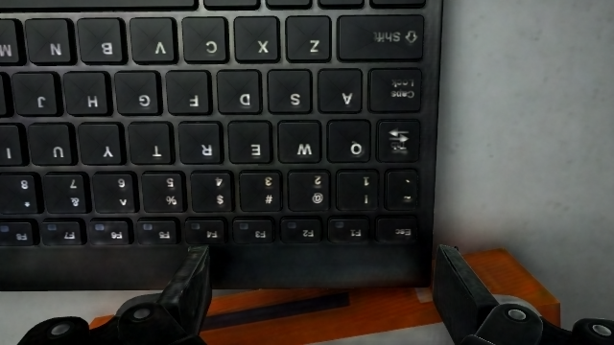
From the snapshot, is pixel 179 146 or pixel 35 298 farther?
pixel 35 298

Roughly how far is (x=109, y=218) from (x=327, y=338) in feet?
0.313

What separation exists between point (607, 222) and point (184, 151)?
184 millimetres

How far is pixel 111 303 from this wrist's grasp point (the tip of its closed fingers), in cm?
10.5

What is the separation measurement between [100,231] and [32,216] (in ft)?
0.093

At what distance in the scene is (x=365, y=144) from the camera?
0.151 meters

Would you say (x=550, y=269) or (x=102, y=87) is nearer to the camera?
(x=102, y=87)

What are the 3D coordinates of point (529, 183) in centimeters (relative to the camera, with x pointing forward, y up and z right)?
(17.5, -0.5, 9.6)

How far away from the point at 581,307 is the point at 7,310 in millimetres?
273

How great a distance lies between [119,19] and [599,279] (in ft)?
0.760

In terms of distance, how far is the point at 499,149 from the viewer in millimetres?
171

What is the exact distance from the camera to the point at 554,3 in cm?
15.5

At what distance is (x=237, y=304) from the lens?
0.595 feet

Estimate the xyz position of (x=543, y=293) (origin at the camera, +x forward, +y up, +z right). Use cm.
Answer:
(14.9, -4.5, 8.7)

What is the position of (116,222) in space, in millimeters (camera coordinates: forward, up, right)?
(156, -19, -73)

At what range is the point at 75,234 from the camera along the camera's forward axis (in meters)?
0.157

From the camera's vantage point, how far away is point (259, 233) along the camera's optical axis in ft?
0.515

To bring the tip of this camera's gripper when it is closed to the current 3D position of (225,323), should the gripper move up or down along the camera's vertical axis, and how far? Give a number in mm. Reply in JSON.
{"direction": "down", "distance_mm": 29}

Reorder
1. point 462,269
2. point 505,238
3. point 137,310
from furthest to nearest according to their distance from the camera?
point 505,238 > point 462,269 > point 137,310

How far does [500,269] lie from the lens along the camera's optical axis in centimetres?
16.8

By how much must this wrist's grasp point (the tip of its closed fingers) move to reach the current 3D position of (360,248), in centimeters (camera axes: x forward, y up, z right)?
(-0.5, 0.4, 1.5)

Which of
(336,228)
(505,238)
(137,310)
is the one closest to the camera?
(137,310)

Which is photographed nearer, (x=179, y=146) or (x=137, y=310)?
(x=137, y=310)

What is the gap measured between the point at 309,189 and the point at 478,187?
76 mm

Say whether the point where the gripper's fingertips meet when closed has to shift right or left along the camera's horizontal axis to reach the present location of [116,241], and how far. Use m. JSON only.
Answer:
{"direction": "left", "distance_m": 0.080}

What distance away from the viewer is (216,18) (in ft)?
0.471

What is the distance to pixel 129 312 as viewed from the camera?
0.108m
